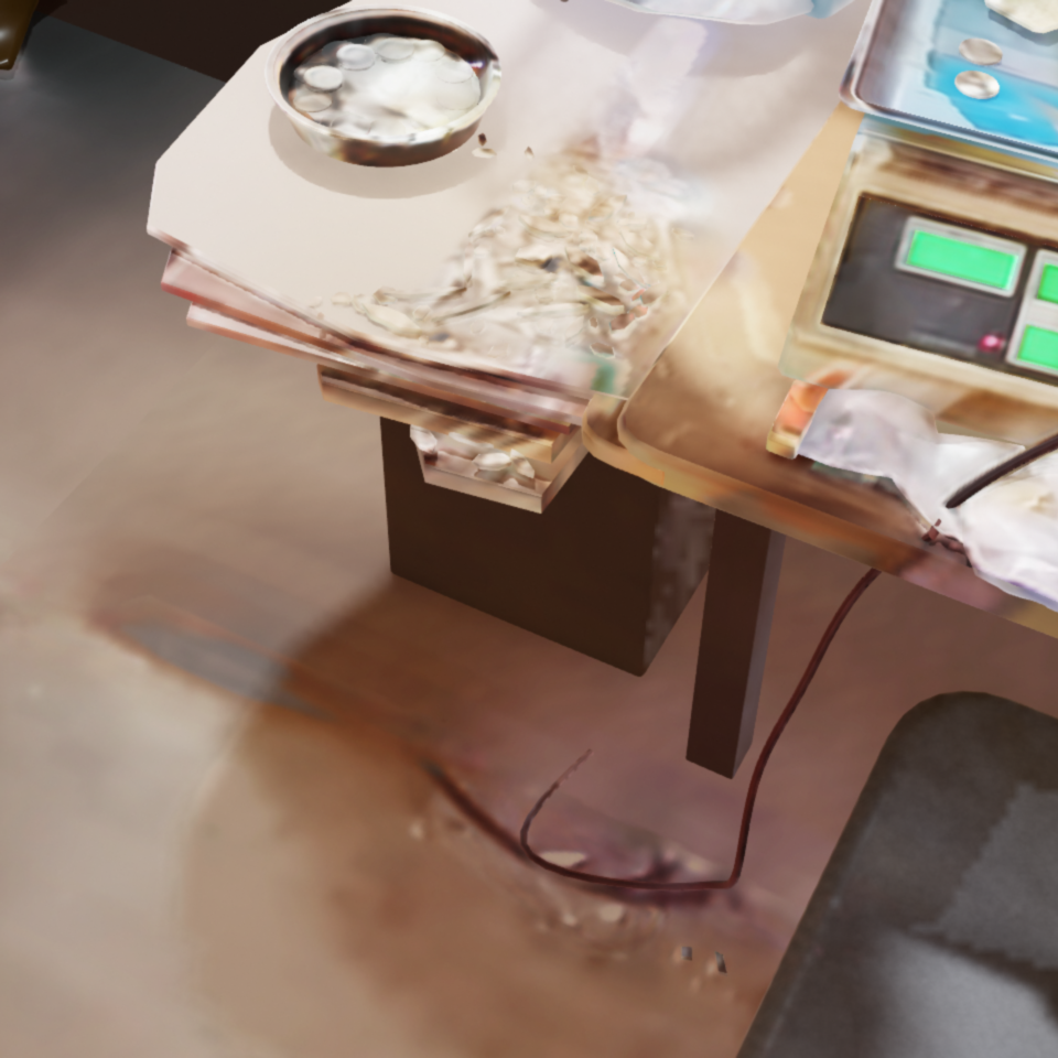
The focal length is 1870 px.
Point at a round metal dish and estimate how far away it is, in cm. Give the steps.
Pixel: (449, 34)
Edge pixels: (266, 85), (500, 85)
Size in pixels = 500 - 266 = 234 px
Actual size ≈ 14.5 cm
Distance from the camera = focal length * actual size / size in pixels = 1870 * 14.5 / 234 = 115.9 cm
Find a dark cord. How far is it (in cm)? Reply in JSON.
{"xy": [528, 820], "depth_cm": 137.4}
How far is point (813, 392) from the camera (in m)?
1.034
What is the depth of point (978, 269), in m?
1.002
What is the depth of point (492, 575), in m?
1.463
